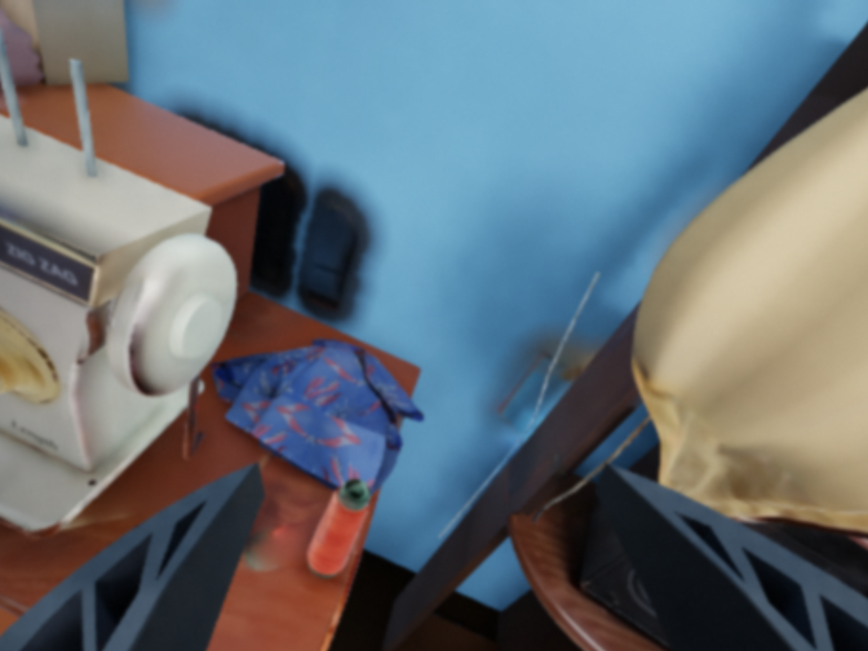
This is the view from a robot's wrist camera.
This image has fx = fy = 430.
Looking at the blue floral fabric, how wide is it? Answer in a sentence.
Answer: Side to side, the width of the blue floral fabric is about 9.1 inches.
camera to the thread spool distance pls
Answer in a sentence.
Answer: The depth at the thread spool is 13.5 inches.
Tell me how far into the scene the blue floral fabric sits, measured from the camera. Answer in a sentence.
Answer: Seen from the camera, the blue floral fabric lies at a depth of 19.2 inches.
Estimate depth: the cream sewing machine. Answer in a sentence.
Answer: The cream sewing machine is at a depth of 8.7 inches.
